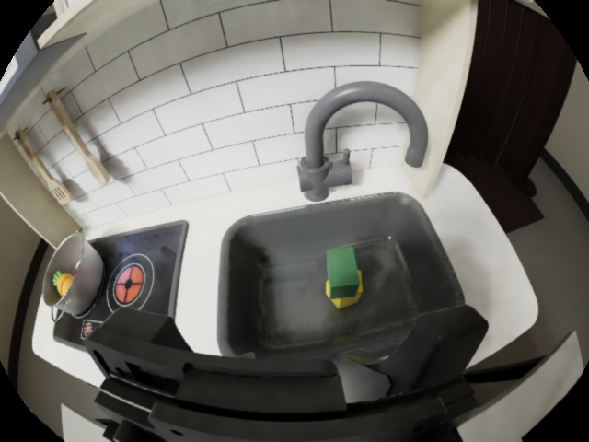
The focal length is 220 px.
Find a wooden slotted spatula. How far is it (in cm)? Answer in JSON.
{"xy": [58, 188], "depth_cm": 20.4}
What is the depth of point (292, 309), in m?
0.254
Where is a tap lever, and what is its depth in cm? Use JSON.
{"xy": [346, 178], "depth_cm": 24.7}
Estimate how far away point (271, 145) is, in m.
0.253
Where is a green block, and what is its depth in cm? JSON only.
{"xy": [340, 281], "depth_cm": 19.1}
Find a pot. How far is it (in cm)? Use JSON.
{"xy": [89, 279], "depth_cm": 20.1}
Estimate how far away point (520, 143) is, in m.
0.795
